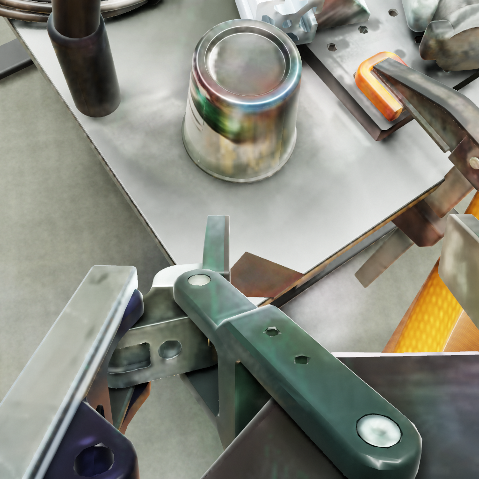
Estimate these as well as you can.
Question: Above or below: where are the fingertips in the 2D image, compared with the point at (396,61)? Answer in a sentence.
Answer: The fingertips appear below the point at (396,61) in the 2D image.

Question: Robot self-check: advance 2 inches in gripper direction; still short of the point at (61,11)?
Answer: Yes

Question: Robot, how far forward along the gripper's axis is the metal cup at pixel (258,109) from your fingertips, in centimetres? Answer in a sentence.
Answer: Along the tool axis, the metal cup at pixel (258,109) sits beyond the tool tip by 9.3 centimetres.

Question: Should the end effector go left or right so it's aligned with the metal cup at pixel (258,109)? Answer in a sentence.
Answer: From the hand's current position, the metal cup at pixel (258,109) is to the left.

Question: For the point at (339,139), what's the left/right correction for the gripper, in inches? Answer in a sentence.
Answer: For the fingers to line up with the point at (339,139), the hand should shift 1.3 inches to the right.

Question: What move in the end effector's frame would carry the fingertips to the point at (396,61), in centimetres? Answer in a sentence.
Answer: The fingertips will meet the point at (396,61) after a gripper-frame move of 6.3 centimetres to the right, 3.4 centimetres up and 16.2 centimetres forward.

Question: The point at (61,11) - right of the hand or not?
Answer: No

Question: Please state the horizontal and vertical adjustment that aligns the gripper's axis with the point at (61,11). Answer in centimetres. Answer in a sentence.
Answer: The in-plane displacement from the gripper axis to the point at (61,11) amounts to 11.0 centimetres to the left and 6.3 centimetres up.

